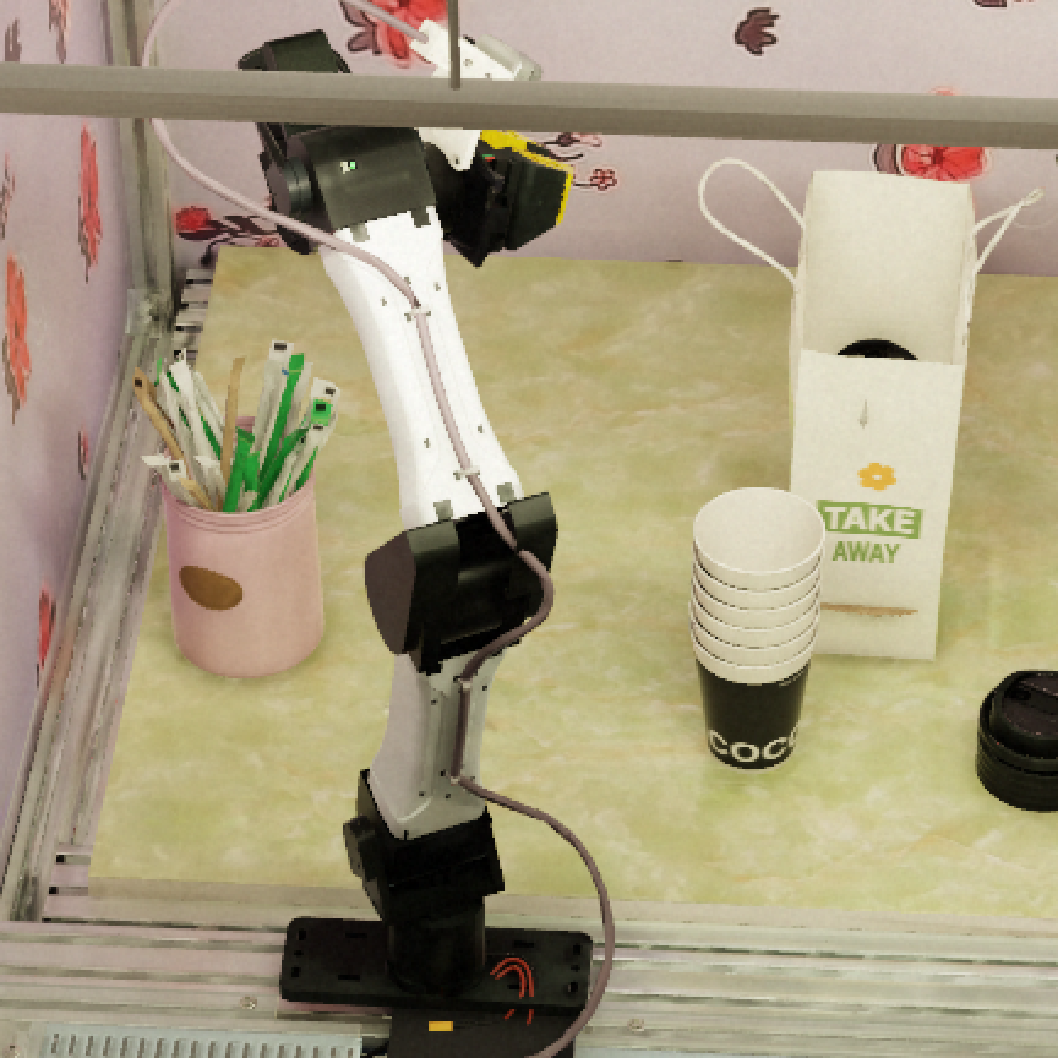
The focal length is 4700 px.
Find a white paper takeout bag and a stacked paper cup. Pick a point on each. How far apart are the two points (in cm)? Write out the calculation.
White paper takeout bag: pixel (912, 238), depth ≈ 332.7 cm
Stacked paper cup: pixel (762, 527), depth ≈ 316.1 cm
Offset across the image ≈ 23.2 cm
Depth offset = 332.7 - 316.1 = 16.6 cm
Straight-line distance = sqrt(offset across the image^2 + depth offset^2) = sqrt(23.2^2 + 16.6^2) = 28.5 cm
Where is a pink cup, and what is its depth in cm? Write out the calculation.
Pixel: (253, 569)
Edges: (169, 579), (320, 566)
Span in the image = sqrt((320 - 169)^2 + (579 - 566)^2) = 152 px
Physical span ≈ 10.5 cm
Distance = focal length * physical span / span in the image = 4700 * 10.5 / 152 = 324.7 cm
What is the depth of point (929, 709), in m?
3.268
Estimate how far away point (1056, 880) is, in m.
3.139
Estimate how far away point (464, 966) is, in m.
3.018
